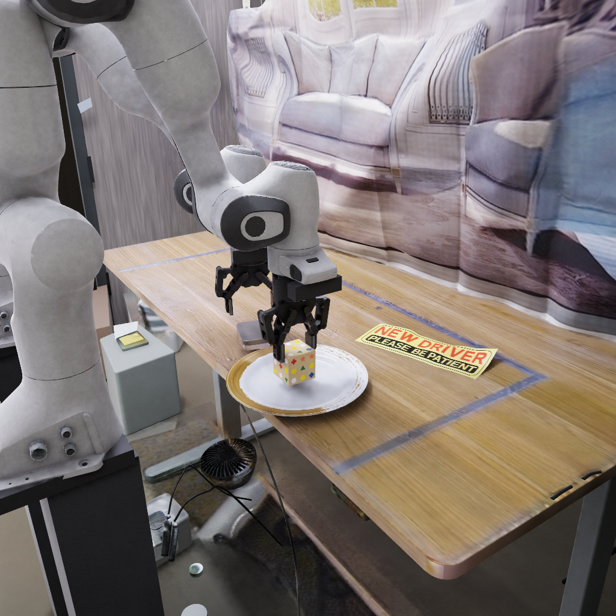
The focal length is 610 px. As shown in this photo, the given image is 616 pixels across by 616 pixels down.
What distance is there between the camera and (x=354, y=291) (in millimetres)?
1547

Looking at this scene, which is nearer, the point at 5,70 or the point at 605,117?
the point at 5,70

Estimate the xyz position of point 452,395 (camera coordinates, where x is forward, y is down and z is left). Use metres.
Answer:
(1.095, 0.157, -0.260)

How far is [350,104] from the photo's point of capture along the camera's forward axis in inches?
66.19

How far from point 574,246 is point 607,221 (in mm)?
84

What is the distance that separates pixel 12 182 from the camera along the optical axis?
79.4cm

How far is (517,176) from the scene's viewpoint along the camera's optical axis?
1.27 meters

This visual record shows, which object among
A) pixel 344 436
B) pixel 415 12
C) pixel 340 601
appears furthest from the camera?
pixel 340 601

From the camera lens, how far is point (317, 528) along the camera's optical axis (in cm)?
198.2

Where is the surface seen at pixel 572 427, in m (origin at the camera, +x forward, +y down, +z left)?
(1.001, 0.196, -0.434)

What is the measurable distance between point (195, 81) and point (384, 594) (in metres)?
1.50

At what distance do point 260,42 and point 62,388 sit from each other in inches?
58.30

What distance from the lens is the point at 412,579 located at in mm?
1789

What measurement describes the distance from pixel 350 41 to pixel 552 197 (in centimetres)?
73.2

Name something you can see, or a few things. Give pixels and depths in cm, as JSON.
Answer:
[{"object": "multicoloured puzzle cube", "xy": [294, 352], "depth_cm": 108.9}, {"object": "fan", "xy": [220, 470], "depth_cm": 213.7}]

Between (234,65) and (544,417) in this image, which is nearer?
(544,417)

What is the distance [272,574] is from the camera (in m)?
1.82

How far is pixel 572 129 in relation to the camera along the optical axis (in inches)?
46.40
